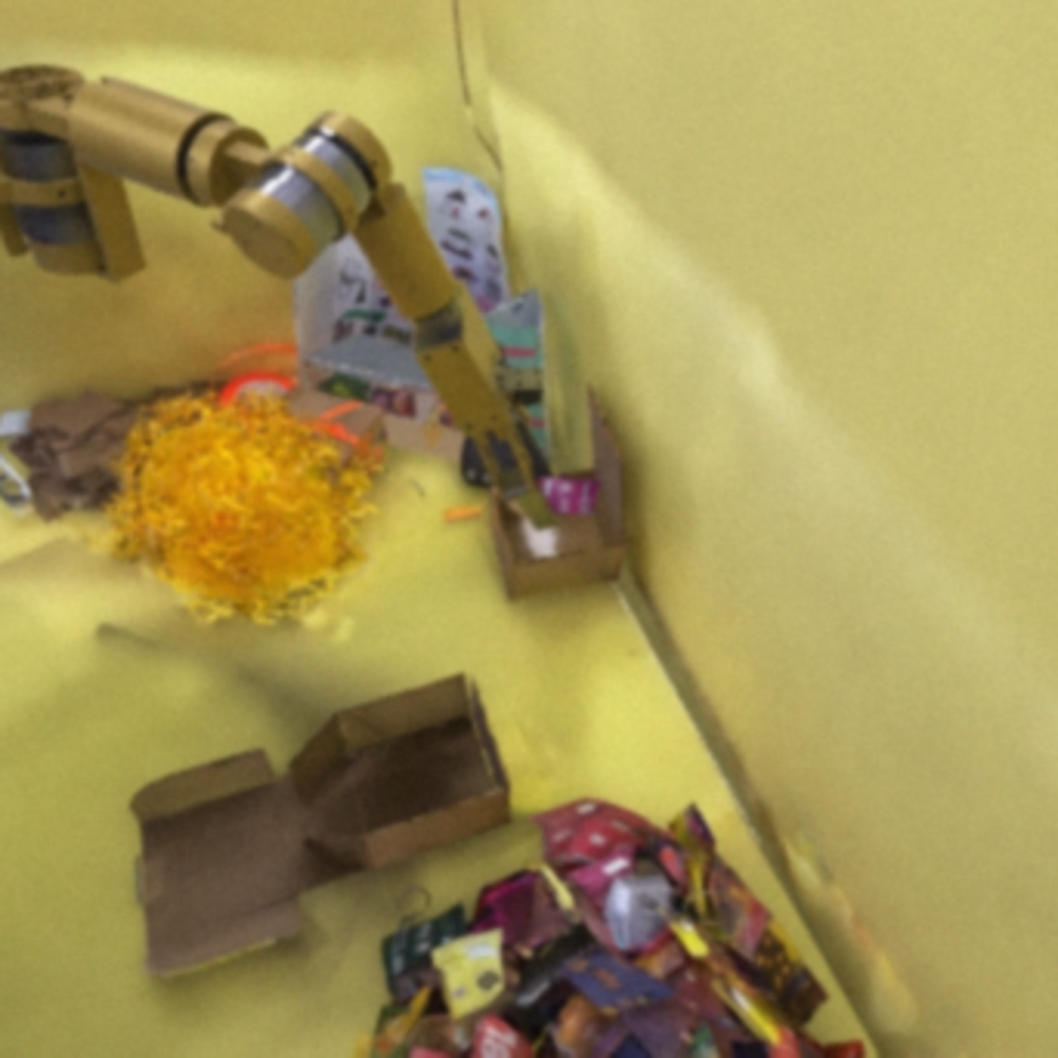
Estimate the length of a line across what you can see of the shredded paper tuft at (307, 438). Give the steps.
True size ≈ 10.0 cm
Opposite edges: (248, 411), (340, 453)
Apparent size = √((340 - 248)² + (453 - 411)²) = 101 px
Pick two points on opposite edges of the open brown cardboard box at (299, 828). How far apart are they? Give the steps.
True size ≈ 28.3 cm
Opposite edges: (136, 889), (500, 754)
Apparent size = √((500 - 136)² + (889 - 754)²) = 388 px
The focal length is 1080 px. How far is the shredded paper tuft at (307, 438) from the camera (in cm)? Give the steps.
Depth = focal length × true size / apparent size = 1080 × 10.0 / 101 = 106.9 cm
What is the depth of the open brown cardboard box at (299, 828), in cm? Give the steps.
Depth = focal length × true size / apparent size = 1080 × 28.3 / 388 = 78.8 cm
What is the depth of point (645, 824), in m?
0.804
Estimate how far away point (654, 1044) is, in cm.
65.6
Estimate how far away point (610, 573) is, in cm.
101.9
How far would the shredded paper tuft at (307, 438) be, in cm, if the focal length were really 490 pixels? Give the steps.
Depth = focal length × true size / apparent size = 490 × 10.0 / 101 = 48.5 cm
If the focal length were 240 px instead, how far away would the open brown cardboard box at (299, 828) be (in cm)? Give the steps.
Depth = focal length × true size / apparent size = 240 × 28.3 / 388 = 17.5 cm
